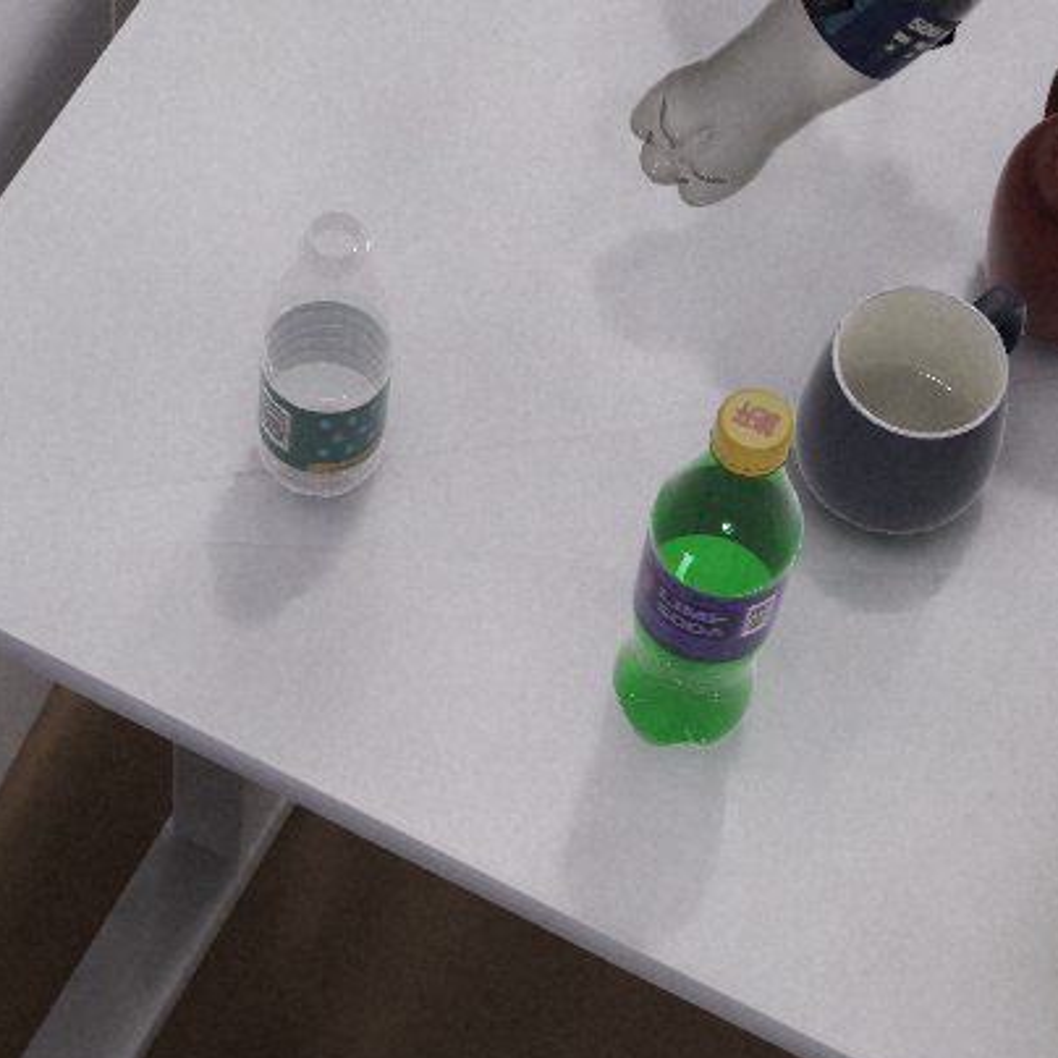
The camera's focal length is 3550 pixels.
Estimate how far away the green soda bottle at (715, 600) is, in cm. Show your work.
True span ≈ 6.2 cm
Endpoints: (633, 580), (777, 616)
Span in the image = √((777 - 633)² + (616 - 580)²) = 148 px
Depth = focal length · true span / span in the image = 3550 · 6.2 / 148 = 148.7 cm
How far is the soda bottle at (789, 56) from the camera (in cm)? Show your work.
True span ≈ 5.4 cm
Endpoints: (757, 13), (829, 110)
Span in the image = √((829 - 757)² + (110 - 13)²) = 121 px
Depth = focal length · true span / span in the image = 3550 · 5.4 / 121 = 158.4 cm
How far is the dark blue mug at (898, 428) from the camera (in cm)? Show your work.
True span ≈ 11.2 cm
Endpoints: (879, 531), (926, 285)
Span in the image = √((926 - 879)² + (531 - 285)²) = 250 px
Depth = focal length · true span / span in the image = 3550 · 11.2 / 250 = 159.0 cm
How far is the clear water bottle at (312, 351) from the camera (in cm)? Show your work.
True span ≈ 5.7 cm
Endpoints: (262, 348), (392, 357)
Span in the image = √((392 - 262)² + (357 - 348)²) = 130 px
Depth = focal length · true span / span in the image = 3550 · 5.7 / 130 = 155.7 cm
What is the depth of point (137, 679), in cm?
157.7
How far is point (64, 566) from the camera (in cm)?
160.3
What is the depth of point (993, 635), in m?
1.600
